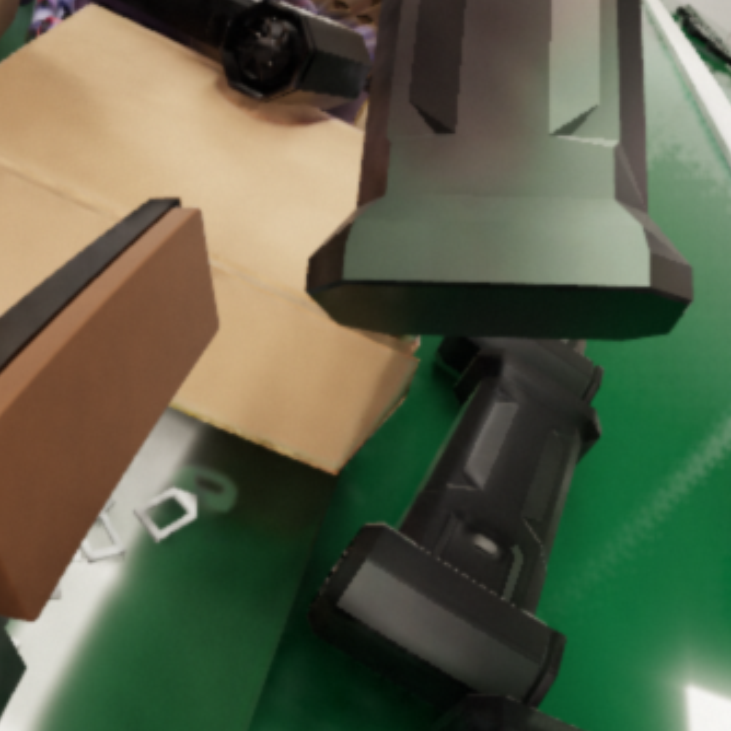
camera distance: the spot at pixel [180, 149] less than the spot at pixel [379, 624]? (yes/no)
Answer:
No.
Tell me how far into the scene the spot at pixel [375, 668] sits, measured from the camera. (in meters) No need to be exact.
Answer:
0.22 metres.
Distance to the spot at pixel [613, 592] exceeds distance to the spot at pixel [176, 331] by how much in meters? No need to be exact.
Answer:
0.22 metres.
Give me the range from the camera to the spot at pixel [145, 550]. (in meters) No need to be exact.
Answer:
0.21 metres.
please estimate depth for the spot at pixel [486, 318]
(in meters) No need to be exact.
Answer:
0.14 metres.
